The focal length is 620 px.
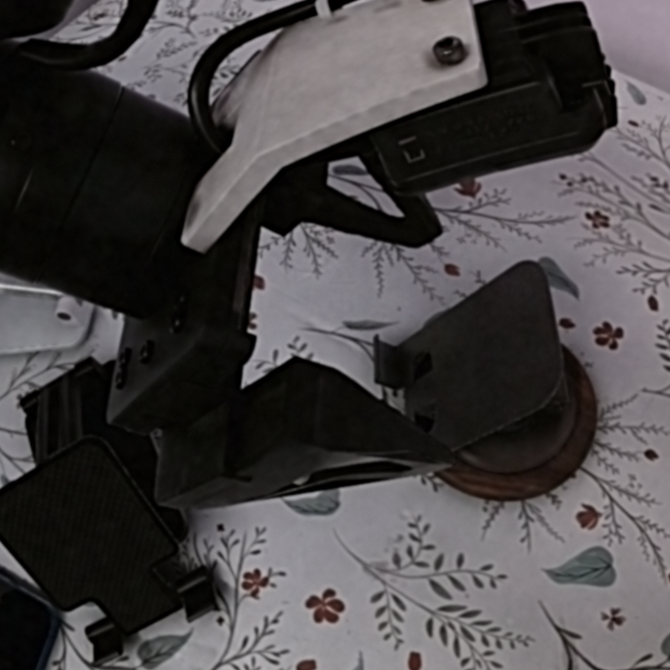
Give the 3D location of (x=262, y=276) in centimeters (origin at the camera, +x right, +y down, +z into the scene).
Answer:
(-4.2, -3.4, 36.0)

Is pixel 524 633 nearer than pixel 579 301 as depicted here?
Yes

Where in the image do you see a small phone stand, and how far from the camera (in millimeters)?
(497, 379), 241 millimeters

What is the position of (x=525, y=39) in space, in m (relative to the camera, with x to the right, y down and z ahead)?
(0.035, -0.058, 0.108)

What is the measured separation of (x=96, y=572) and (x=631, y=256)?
328 millimetres

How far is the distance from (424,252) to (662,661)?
9.83 inches

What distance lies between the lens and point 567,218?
0.35m

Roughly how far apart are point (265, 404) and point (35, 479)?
0.15m

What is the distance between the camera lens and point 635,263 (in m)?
0.33

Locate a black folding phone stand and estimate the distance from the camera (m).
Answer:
[97, 547], 0.248 m

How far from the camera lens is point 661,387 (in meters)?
0.29

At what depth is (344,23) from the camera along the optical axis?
0.419ft

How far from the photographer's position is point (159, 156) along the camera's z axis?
0.453 feet

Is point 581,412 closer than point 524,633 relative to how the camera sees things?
No

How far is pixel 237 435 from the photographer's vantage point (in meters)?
0.14

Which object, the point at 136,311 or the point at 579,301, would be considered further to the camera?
the point at 579,301

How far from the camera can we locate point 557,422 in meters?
0.28

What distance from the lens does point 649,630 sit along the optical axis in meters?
0.23

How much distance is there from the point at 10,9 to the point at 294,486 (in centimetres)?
14.2
